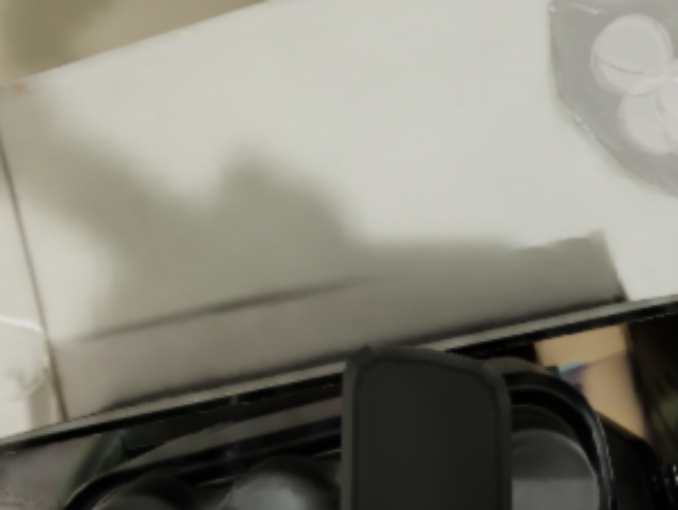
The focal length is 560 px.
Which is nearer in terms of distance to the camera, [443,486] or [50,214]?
[443,486]

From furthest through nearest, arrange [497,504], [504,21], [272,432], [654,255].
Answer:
1. [504,21]
2. [654,255]
3. [272,432]
4. [497,504]

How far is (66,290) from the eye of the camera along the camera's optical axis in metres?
0.304

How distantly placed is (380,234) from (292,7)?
0.127 meters

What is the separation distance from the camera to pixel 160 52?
307 millimetres

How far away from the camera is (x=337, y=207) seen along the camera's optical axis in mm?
282

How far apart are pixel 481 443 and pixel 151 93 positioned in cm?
26.2

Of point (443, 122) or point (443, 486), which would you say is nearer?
point (443, 486)

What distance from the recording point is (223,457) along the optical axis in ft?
0.697

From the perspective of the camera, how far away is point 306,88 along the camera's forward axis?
29.1cm

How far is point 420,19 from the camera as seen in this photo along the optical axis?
11.15 inches

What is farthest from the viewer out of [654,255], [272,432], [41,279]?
[41,279]

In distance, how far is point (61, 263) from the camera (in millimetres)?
306

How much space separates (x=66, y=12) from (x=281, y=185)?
3.423 ft

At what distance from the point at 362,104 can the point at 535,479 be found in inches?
7.61

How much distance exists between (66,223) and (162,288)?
0.061 meters

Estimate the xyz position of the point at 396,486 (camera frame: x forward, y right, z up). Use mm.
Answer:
(110, 12, -46)

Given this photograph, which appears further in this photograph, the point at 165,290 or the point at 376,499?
the point at 165,290

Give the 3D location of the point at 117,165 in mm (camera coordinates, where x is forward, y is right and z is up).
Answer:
(305, -111, 46)

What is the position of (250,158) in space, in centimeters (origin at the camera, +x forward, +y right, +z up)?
(29.3, -4.3, 4.9)

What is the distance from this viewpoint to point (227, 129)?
296 mm

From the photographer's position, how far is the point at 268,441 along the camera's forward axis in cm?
21.0

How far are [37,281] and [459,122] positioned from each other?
22.8cm
